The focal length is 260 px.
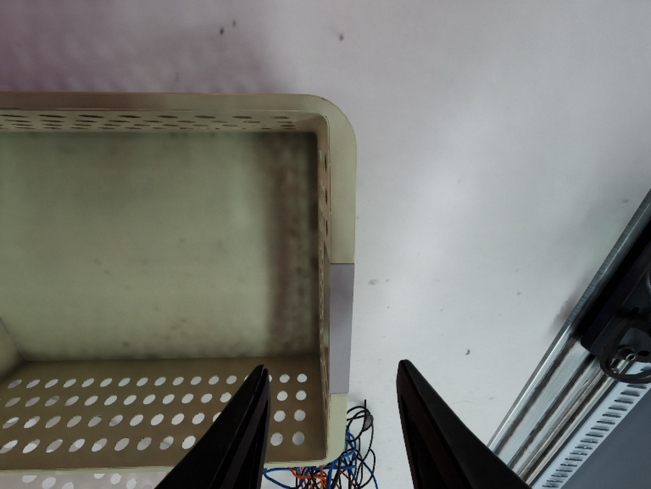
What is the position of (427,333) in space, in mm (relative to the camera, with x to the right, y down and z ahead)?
(93, 81, 236)

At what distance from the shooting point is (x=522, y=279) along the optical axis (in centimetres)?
21.7

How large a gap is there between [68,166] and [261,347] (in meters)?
0.195

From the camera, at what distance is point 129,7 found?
0.145m

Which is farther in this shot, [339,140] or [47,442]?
[47,442]

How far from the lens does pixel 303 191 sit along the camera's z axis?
18.3 centimetres

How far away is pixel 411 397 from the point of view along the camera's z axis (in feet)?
0.252

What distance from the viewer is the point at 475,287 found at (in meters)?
0.219

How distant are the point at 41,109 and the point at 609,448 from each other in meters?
0.576

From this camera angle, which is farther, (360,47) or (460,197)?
(460,197)

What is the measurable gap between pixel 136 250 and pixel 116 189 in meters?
0.046

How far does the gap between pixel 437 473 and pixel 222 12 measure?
0.230 m

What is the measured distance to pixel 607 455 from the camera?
31.8cm

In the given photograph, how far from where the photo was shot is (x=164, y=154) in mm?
172

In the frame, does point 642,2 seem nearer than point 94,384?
Yes

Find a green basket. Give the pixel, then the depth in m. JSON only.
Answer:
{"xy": [222, 283], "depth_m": 0.209}

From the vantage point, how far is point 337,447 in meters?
0.159

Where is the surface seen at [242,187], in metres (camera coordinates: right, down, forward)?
(-0.059, -0.040, 0.181)
